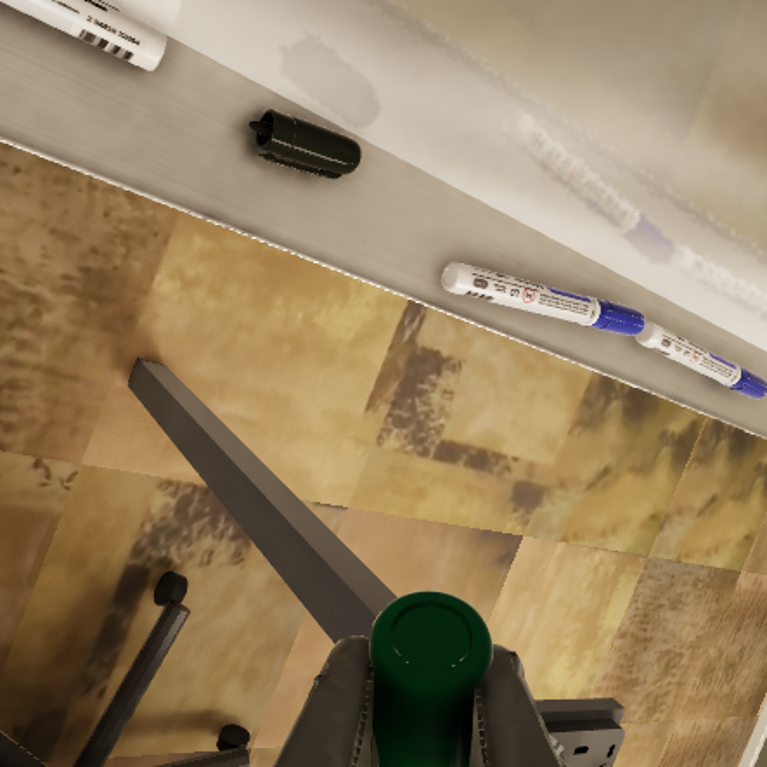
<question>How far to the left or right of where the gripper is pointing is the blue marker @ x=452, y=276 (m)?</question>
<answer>right: 0.007 meters</answer>
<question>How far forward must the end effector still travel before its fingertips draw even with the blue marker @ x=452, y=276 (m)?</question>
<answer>0.260 meters</answer>
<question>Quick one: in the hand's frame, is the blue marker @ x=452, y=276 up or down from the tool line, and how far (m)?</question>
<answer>down: 0.070 meters</answer>
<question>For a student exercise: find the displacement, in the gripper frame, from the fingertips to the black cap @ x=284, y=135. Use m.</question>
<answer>left: 0.059 meters; up: 0.006 meters; forward: 0.218 meters</answer>
